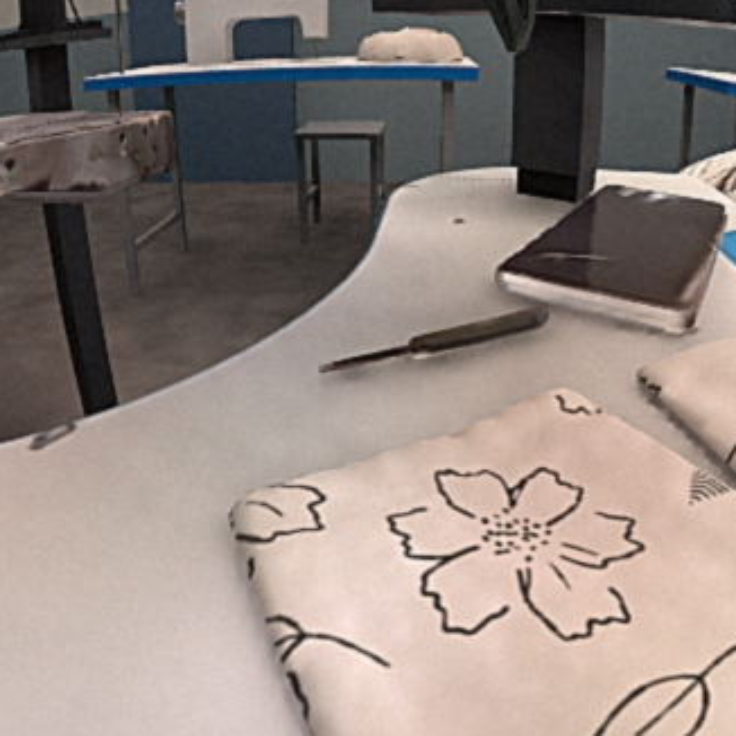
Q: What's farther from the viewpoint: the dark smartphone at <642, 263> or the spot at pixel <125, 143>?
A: The spot at pixel <125, 143>
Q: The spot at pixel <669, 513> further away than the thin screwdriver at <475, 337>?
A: No
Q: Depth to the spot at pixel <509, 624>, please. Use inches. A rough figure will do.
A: Roughly 4 in
